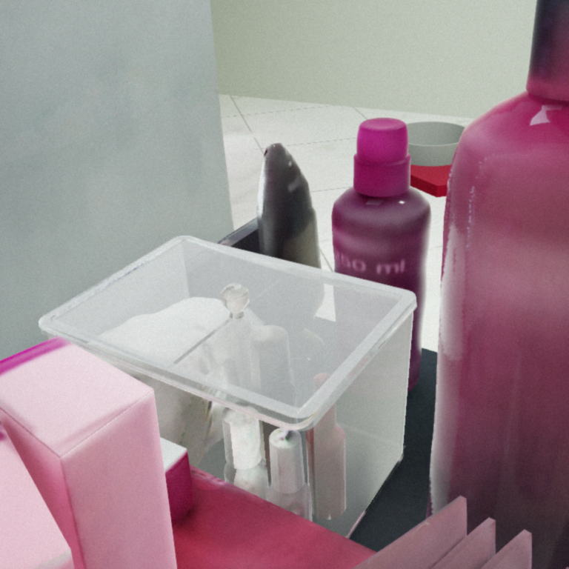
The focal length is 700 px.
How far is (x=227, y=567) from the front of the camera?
0.253 meters

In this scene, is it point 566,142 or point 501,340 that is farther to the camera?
point 501,340

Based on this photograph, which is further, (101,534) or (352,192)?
(352,192)

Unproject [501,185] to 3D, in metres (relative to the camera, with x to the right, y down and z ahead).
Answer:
(0.056, -0.026, 0.183)

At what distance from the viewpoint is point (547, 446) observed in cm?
21.0

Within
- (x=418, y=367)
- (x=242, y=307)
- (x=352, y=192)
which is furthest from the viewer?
(x=418, y=367)

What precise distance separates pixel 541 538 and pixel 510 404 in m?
0.054

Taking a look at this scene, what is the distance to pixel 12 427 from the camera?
0.160 meters

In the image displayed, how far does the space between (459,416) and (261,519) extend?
9.3 centimetres

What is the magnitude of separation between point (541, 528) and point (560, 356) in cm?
6.7

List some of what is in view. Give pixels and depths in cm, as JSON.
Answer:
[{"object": "translucent box lid", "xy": [227, 348], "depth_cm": 29.4}]

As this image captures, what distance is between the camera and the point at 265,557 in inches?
10.08

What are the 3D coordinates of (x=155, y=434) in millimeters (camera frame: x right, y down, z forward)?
(-31, 36, 170)

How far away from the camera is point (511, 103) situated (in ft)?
0.639

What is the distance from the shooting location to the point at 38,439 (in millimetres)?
151

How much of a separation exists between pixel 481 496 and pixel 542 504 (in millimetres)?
19

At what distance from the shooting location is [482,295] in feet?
0.652

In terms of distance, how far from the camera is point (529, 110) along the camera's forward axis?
0.186 metres
